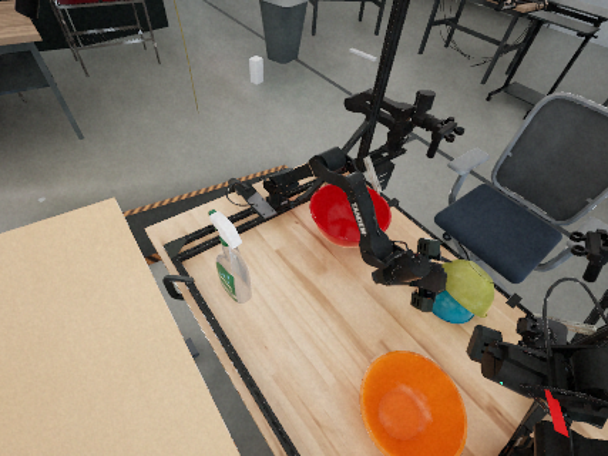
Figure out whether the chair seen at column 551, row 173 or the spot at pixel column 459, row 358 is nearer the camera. spot at pixel column 459, row 358
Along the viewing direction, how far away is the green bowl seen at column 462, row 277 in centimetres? 79.9
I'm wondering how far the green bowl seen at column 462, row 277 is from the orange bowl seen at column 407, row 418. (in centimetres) 36.6
